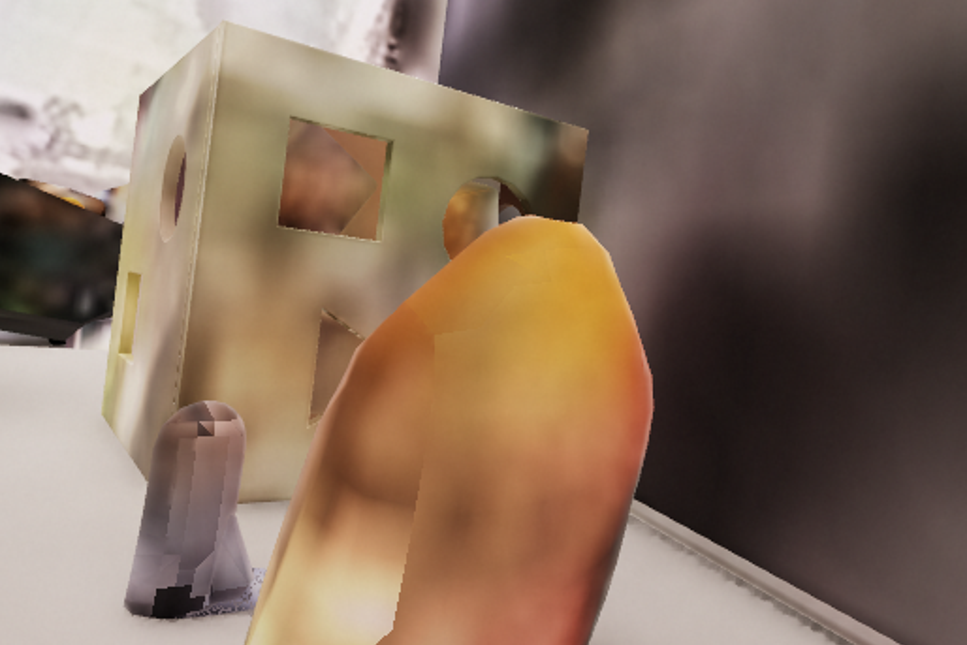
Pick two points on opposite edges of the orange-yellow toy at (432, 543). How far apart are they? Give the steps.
Actual size ≈ 5.1 cm
Edges: (295, 488), (600, 611)
Apparent size = √((600 - 295)² + (611 - 488)²) = 329 px
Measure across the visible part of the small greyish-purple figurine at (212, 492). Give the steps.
Actual size ≈ 4.3 cm
Edges: (189, 618), (229, 406)
Apparent size = √((229 - 189)² + (618 - 406)²) = 216 px
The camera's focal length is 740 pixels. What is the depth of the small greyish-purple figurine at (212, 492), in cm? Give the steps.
Depth = focal length × actual size / apparent size = 740 × 4.3 / 216 = 14.7 cm
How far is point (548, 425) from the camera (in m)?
0.11
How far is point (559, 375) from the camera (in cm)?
10.8
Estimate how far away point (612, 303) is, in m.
0.12
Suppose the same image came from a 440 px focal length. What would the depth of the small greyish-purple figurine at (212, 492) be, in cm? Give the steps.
Depth = focal length × actual size / apparent size = 440 × 4.3 / 216 = 8.8 cm
